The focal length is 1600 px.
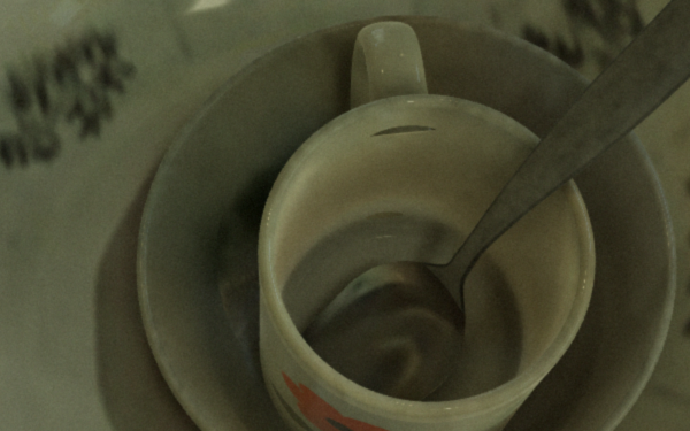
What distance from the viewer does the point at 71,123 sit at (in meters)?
0.519

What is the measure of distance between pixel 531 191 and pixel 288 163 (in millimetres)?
61

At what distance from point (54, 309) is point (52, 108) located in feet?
0.219

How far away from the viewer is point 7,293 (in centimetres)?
49.9

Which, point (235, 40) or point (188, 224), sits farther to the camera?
point (235, 40)

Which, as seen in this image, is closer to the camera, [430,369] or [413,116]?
[413,116]

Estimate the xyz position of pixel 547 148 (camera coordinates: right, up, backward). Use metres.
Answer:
(0.050, 0.016, -0.395)

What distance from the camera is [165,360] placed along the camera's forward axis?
16.69 inches

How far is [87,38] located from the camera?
0.522 meters

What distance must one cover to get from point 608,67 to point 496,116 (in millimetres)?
34

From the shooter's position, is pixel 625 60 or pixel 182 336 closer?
pixel 625 60

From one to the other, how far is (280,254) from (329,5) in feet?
0.423

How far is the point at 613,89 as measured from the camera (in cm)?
38.1

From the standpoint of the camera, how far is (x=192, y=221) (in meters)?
0.465

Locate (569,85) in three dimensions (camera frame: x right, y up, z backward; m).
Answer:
(0.064, 0.037, -0.456)

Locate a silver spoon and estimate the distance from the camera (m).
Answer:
(373,344), 0.461 m

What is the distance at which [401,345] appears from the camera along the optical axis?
0.457 metres

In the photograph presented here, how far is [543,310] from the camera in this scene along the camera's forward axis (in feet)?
1.445
